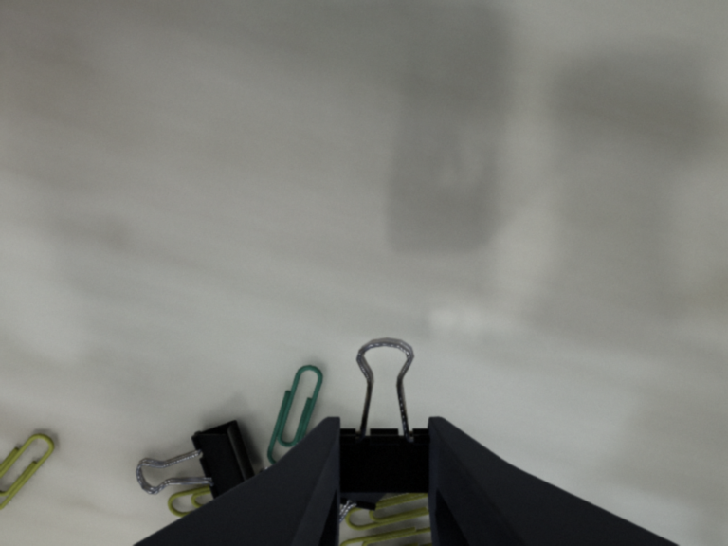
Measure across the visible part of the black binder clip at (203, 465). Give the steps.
True size ≈ 3.3 cm
Endpoints: (141, 487), (247, 450)
Apparent size = √((247 − 141)² + (487 − 450)²) = 112 px
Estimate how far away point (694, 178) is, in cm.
13.5
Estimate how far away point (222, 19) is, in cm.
12.4
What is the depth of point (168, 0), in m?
0.123
